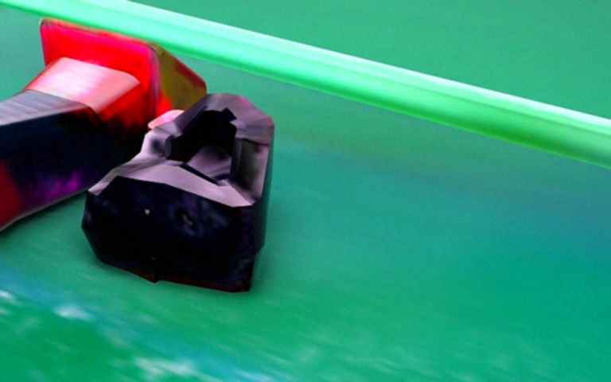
[request] which of the point at (476, 21) and the point at (589, 286) does the camera see from farther away
[reply] point at (476, 21)
[request] Can you tell how far the point at (41, 379) is from the camera? Report lengths in metres.
[reply] 0.293
[request] What's the camera depth reading for the point at (175, 235)? Report lengths in metres.
[reply] 0.326
[request] Need the farther of the point at (110, 106) and the point at (303, 317) from the camera.
[reply] point at (110, 106)
[request] Depth to the point at (478, 298), please. Report lengths in metres.
[reply] 0.344
[request] how far away is the point at (303, 317) from the point at (476, 21)
Report lengths in metres.
[reply] 0.352
[request] Please determine how far apart the point at (478, 298) and the point at (589, 286) are. Report lengths in metres.
[reply] 0.047
